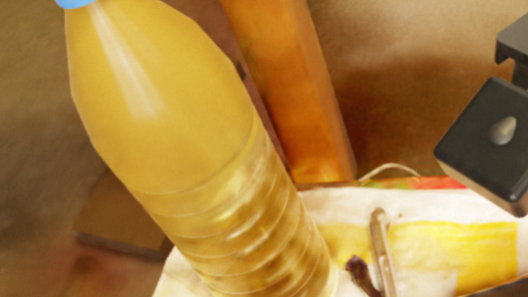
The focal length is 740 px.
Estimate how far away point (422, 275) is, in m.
0.502
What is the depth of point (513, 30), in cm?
34.8
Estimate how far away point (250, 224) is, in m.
0.420
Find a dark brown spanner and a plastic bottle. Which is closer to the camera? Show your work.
Dark brown spanner: at (370, 292), depth: about 50.1 cm
Plastic bottle: at (205, 152), depth: about 37.1 cm
Compare the depths: 37.1 < 50.1
Closer to the camera: plastic bottle
